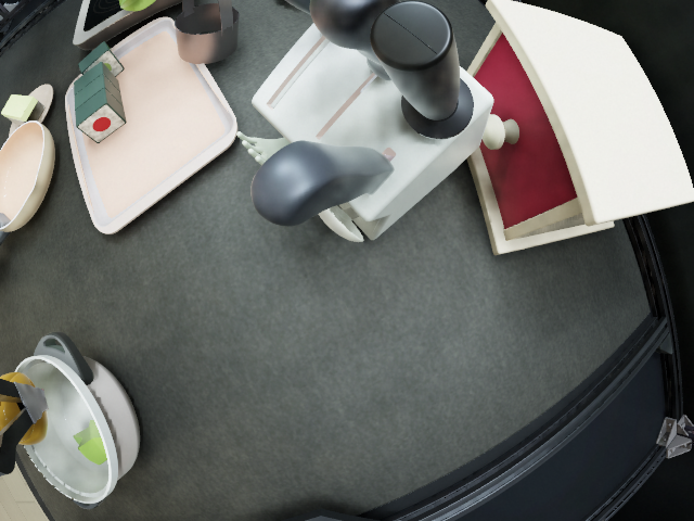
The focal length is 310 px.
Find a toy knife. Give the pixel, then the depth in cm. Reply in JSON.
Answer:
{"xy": [277, 197], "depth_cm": 5.7}

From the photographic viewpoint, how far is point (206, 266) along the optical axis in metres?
0.208

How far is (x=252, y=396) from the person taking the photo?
198mm

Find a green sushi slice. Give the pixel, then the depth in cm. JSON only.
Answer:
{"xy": [106, 117], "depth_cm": 19.4}

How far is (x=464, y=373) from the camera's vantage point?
0.209 meters

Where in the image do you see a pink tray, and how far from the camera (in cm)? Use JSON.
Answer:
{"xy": [159, 116], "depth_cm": 21.9}

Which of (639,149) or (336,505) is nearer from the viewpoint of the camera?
(639,149)

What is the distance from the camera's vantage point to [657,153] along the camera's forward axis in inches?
4.93

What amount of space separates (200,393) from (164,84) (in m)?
0.268

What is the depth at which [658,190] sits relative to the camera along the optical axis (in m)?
0.121

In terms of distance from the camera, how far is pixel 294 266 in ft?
0.696

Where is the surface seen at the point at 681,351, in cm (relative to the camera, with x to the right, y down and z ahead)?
(39.3, 10.6, 20.5)

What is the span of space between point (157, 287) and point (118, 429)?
0.361 feet

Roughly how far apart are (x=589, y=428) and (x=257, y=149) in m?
0.359

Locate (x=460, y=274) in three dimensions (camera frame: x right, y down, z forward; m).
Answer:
(0.083, 0.010, 0.218)

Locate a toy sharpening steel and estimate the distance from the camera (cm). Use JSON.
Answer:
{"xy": [420, 71], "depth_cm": 4.4}

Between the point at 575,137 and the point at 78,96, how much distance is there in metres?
0.370

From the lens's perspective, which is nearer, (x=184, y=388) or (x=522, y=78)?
(x=522, y=78)

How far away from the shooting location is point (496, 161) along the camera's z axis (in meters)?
0.205

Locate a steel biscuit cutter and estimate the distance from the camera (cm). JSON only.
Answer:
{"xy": [202, 15], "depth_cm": 21.0}

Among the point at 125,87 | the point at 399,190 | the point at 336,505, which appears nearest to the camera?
the point at 399,190

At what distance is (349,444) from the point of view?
19.8 cm
